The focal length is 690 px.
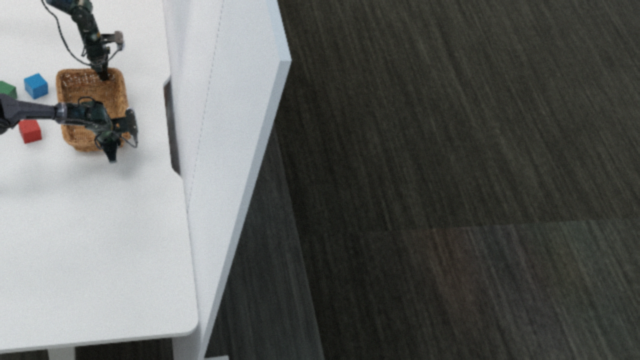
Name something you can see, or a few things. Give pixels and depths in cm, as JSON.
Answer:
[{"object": "blue cube", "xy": [34, 87], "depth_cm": 207.9}]

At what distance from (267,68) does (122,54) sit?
138.4 cm

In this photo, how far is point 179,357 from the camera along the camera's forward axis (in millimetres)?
2332

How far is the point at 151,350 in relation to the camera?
8.260 ft

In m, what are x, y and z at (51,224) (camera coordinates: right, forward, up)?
(-0.734, 1.888, -0.122)

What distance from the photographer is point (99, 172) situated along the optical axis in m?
2.021

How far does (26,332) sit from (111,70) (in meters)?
0.858

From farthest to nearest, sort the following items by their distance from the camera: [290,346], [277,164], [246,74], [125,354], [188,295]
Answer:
1. [277,164]
2. [290,346]
3. [125,354]
4. [188,295]
5. [246,74]

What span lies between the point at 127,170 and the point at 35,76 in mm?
416

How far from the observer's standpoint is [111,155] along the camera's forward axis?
194.9 cm

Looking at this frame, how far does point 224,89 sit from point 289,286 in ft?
4.983

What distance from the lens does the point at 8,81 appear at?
83.85 inches

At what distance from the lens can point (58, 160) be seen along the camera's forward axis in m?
2.011

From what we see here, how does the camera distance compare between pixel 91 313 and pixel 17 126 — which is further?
pixel 17 126

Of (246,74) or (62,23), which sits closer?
(246,74)

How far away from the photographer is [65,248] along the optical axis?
1858 mm

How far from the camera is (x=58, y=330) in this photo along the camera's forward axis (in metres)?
1.727

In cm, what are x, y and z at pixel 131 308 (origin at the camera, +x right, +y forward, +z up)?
(-49.3, 180.6, -33.6)
